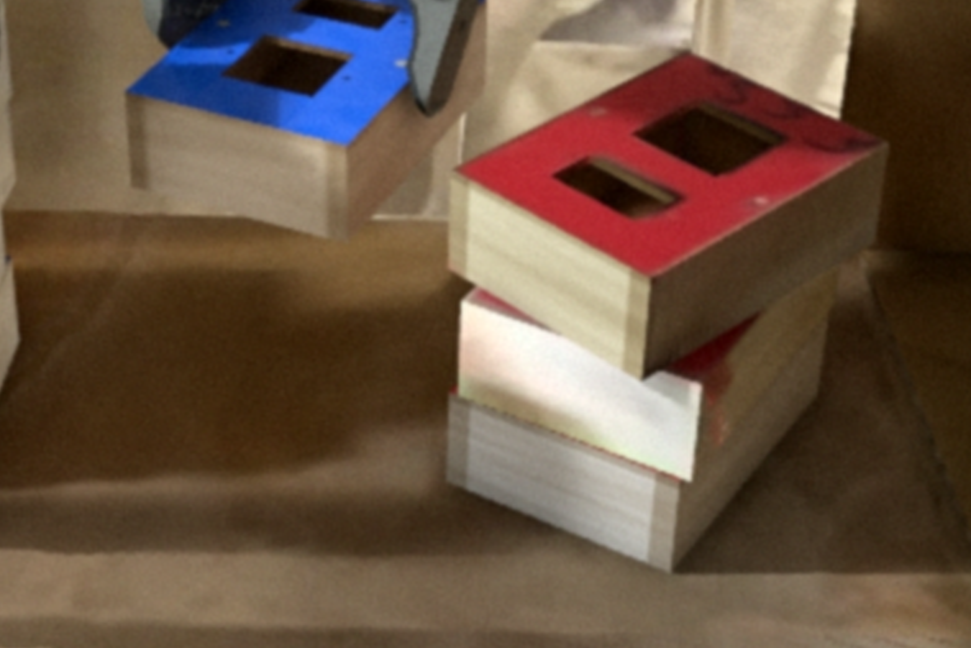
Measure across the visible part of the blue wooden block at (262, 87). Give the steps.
True size ≈ 10.7 cm
Edge pixels: (153, 65), (450, 126)
Size in pixels = √((450 − 153)² + (126 − 65)²) = 303 px
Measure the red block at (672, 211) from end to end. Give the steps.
True size ≈ 12.5 cm
Edge pixels: (499, 298), (847, 124)
Size in pixels = √((847 − 499)² + (298 − 124)²) = 389 px
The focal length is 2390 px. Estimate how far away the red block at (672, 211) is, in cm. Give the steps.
Distance = focal length × true size ÷ size in pixels = 2390 × 12.5 ÷ 389 = 76.8 cm
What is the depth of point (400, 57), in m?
0.802
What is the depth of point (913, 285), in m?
0.868
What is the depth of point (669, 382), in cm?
71.7
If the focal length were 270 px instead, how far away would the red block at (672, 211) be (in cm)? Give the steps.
Distance = focal length × true size ÷ size in pixels = 270 × 12.5 ÷ 389 = 8.7 cm
